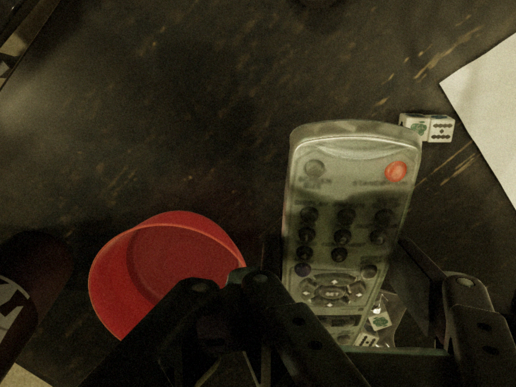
How much more must the gripper move forward for its fingers to be level with the white die at (436, 132), in millimeters? Number only.
98

Gripper needs to face the white die at (436, 132). What's the shift across and up/down, in millimeters? Number only. Positive means right and down.
[+82, -42]

